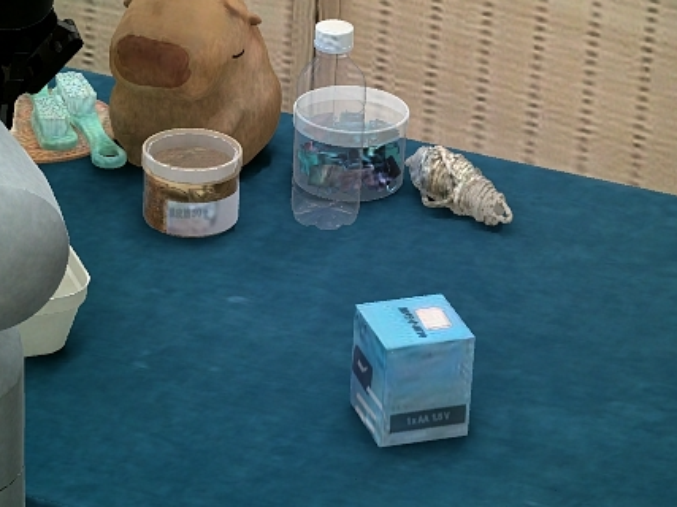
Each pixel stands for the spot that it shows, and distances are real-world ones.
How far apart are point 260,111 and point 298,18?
2.236ft

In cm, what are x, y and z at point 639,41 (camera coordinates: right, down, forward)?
(30.7, -21.6, 315.7)

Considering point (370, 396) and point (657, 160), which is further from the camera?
point (657, 160)

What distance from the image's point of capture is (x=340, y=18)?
3.329 metres

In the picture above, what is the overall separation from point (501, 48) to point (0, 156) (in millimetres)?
1509

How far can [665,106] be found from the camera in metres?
3.171

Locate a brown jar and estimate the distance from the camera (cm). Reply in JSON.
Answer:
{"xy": [191, 206], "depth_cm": 257.6}

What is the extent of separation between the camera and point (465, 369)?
7.521 ft

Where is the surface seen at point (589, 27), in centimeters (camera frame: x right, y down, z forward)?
(25.7, -23.2, 318.0)

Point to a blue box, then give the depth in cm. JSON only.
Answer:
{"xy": [406, 387], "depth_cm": 228.1}

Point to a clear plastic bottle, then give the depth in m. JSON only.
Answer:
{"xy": [327, 151], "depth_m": 2.581}

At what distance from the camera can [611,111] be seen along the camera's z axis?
3204 mm

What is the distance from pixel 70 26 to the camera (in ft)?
7.577

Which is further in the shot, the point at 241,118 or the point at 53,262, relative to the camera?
the point at 241,118

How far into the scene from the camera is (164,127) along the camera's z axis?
2676 mm

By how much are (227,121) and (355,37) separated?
0.696 meters

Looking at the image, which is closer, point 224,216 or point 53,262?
point 53,262

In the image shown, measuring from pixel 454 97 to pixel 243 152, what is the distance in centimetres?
64.9

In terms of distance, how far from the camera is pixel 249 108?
266.9 centimetres

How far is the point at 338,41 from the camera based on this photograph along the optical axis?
2.551 meters
